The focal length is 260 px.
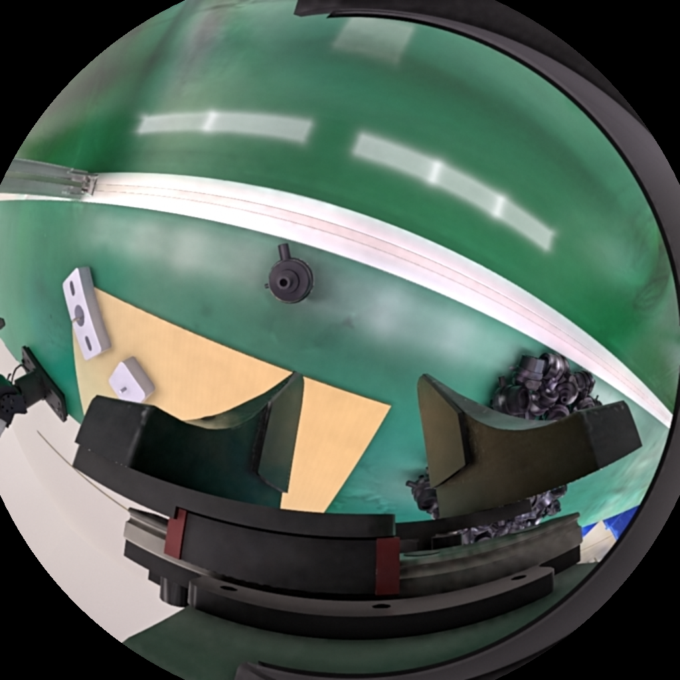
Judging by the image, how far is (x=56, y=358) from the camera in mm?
256

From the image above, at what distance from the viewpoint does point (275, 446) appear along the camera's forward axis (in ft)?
0.32

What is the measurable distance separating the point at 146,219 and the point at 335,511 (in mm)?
429

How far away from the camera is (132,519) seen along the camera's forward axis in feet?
0.09

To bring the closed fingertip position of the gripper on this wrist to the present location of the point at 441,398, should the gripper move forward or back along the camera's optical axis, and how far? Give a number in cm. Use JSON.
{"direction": "back", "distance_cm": 4.0}

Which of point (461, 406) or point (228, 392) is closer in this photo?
point (461, 406)

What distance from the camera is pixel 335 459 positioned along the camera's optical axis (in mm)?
267

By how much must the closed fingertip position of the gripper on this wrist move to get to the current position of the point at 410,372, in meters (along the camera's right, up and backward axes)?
(0.056, -0.014, -0.097)

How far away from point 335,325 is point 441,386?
5.08 inches

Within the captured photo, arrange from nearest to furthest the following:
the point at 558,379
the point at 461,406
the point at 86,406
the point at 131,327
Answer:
the point at 461,406 < the point at 558,379 < the point at 131,327 < the point at 86,406

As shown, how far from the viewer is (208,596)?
17mm

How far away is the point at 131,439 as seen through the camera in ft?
0.10

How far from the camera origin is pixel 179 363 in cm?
24.0

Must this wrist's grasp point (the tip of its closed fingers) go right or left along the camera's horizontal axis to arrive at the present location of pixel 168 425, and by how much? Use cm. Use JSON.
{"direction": "left", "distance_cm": 4.3}

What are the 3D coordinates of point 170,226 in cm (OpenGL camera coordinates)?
(-17.1, 11.4, -20.2)

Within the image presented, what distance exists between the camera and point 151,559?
23 millimetres

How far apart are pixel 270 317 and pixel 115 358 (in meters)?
0.23

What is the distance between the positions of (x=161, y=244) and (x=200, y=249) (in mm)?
51

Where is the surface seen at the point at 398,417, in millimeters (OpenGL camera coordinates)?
(61, -80, -253)

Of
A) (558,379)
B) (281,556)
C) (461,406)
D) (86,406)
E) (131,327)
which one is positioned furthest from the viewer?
(86,406)

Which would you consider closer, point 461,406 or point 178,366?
point 461,406

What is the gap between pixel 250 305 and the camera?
0.22 m

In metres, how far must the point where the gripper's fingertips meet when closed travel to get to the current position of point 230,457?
0.09

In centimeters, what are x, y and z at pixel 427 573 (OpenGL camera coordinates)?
(1.2, -3.3, -2.4)

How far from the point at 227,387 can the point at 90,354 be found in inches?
8.27

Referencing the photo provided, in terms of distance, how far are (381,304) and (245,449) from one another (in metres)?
0.17

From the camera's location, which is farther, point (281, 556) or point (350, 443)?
point (350, 443)
